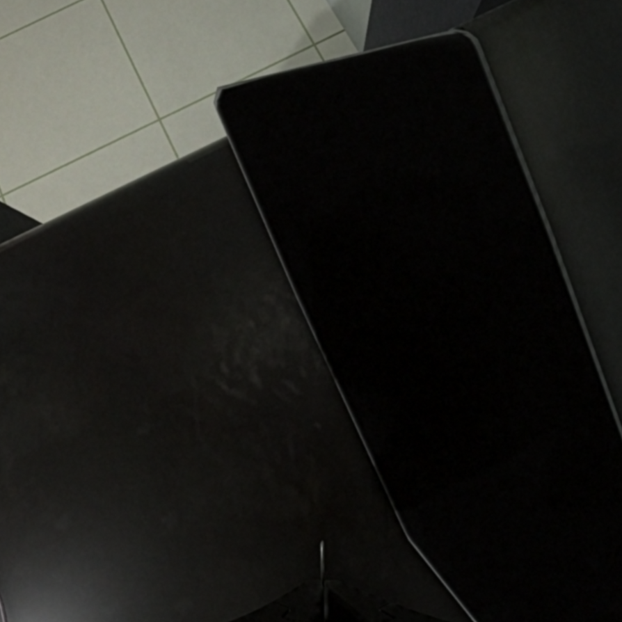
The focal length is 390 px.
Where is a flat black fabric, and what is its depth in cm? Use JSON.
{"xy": [483, 383], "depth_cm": 14.2}
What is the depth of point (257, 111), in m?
0.162
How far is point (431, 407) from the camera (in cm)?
14.3
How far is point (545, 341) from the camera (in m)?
0.146
